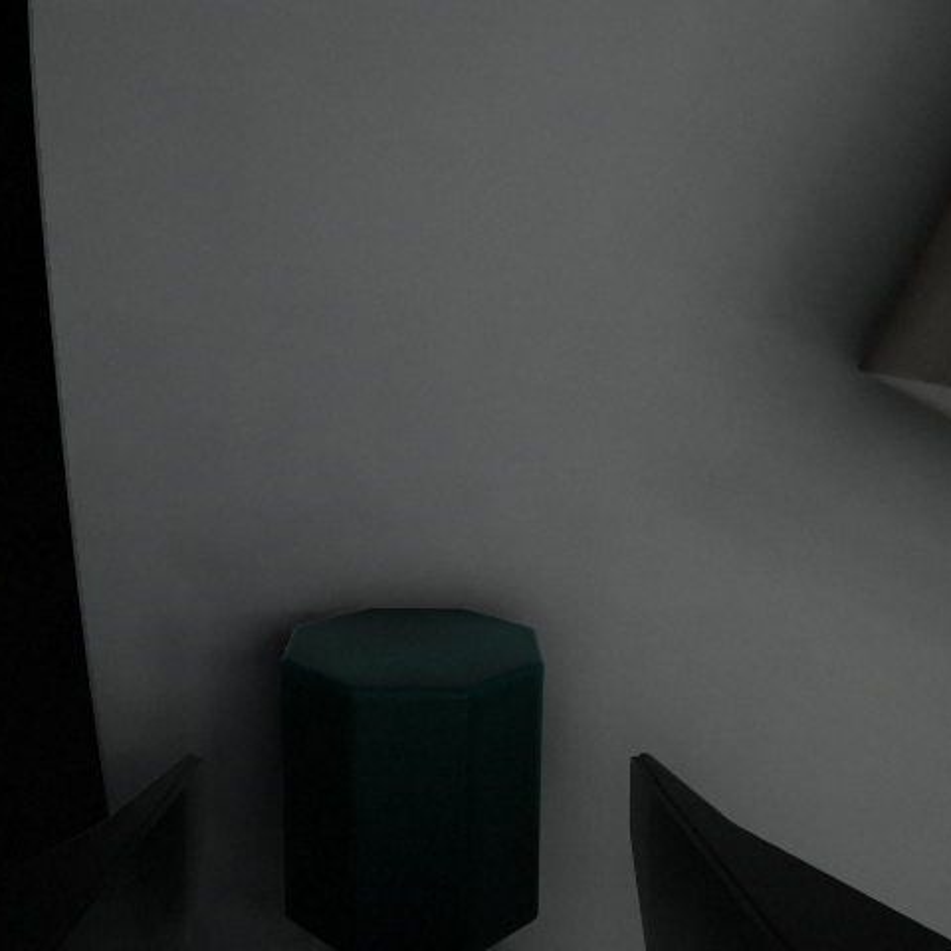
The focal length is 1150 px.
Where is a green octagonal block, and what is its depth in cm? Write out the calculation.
Location: (430, 777)
Edges: (281, 779), (540, 779)
Apparent span = 540 − 281 = 259 px
True span ≈ 3.7 cm
Distance = focal length × true span / apparent span = 1150 × 3.7 / 259 = 16.4 cm
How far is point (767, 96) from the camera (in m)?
0.177
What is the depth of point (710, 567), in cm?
18.8
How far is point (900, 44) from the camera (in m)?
0.175
